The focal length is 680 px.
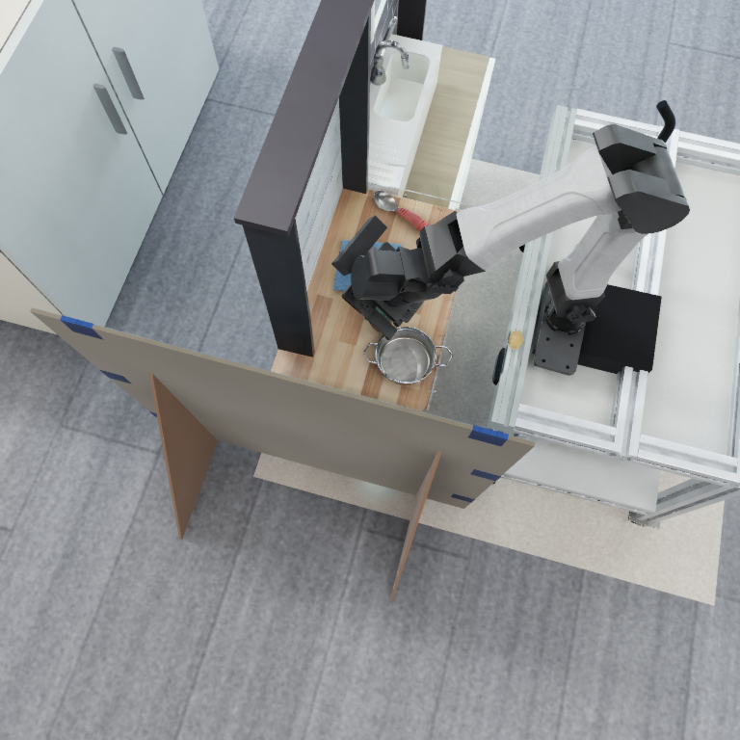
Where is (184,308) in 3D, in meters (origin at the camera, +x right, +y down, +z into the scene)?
(-0.467, -0.154, 1.722)

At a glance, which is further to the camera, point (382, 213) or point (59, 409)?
point (59, 409)

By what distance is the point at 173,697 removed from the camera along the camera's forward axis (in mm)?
1417

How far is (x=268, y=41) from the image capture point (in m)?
2.025

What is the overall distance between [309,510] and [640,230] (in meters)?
0.997

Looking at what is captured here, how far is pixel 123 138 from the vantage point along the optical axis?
1520 mm

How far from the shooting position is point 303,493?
61.64 inches

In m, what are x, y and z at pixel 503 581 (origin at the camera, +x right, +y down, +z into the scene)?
(0.294, 0.466, 1.505)

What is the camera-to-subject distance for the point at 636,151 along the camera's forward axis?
768mm

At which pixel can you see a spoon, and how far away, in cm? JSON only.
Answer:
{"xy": [386, 205], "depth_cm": 122.9}

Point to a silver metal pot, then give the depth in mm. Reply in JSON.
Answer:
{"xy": [413, 366], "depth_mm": 1124}

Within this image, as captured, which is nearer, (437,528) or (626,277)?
(626,277)

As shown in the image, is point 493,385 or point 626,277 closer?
point 626,277

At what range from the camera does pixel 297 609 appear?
1.479m

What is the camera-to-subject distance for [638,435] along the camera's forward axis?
1101mm

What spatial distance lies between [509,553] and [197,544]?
2.286 ft

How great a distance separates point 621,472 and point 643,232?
0.715 meters

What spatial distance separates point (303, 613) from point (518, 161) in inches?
51.21

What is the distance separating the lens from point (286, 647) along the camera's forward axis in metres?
1.452
